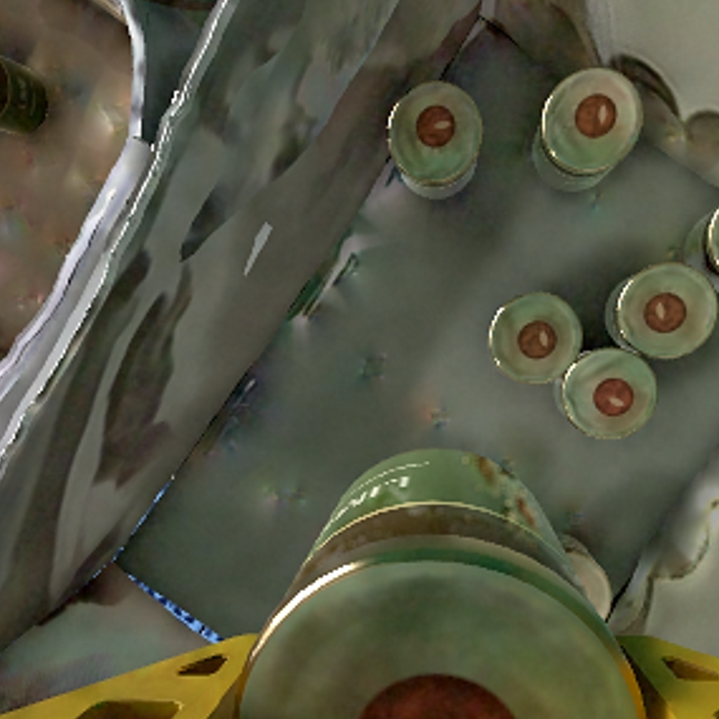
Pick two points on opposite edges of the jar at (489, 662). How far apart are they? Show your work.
Physical size ≈ 4.3 cm
Endpoints: (245, 662), (628, 662)
Apparent size = 628 − 245 = 383 px
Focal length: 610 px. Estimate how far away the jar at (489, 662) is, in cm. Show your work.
Distance from the camera = focal length × physical size ÷ apparent size = 610 × 4.3 ÷ 383 = 6.8 cm
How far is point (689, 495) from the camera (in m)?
0.371
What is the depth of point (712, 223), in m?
0.303
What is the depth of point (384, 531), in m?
0.079
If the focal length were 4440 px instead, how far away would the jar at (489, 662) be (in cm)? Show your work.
Distance from the camera = focal length × physical size ÷ apparent size = 4440 × 4.3 ÷ 383 = 49.8 cm
